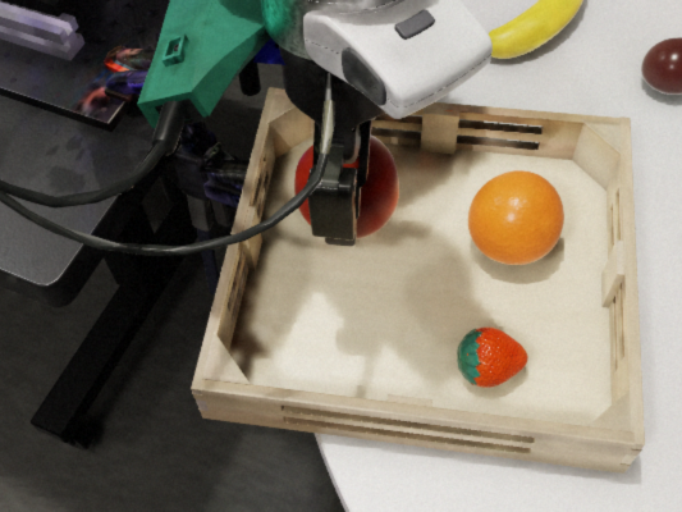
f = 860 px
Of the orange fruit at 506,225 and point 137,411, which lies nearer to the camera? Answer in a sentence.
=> Comparing how far the orange fruit at 506,225 and point 137,411 are from the camera, the nearer is the orange fruit at 506,225.
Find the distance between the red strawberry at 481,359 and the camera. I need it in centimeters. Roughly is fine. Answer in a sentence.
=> The distance from the camera to the red strawberry at 481,359 is 60 cm.
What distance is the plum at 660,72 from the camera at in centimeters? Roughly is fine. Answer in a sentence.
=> In this image, the depth of the plum at 660,72 is roughly 76 cm.
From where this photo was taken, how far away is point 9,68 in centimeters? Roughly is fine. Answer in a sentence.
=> The distance from the camera to point 9,68 comes out to 81 cm.
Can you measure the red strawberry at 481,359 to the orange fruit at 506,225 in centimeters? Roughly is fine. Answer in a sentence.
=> The real-world distance between the red strawberry at 481,359 and the orange fruit at 506,225 is approximately 10 cm.
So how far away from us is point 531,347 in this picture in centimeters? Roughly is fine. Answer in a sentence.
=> The depth of point 531,347 is 65 cm.
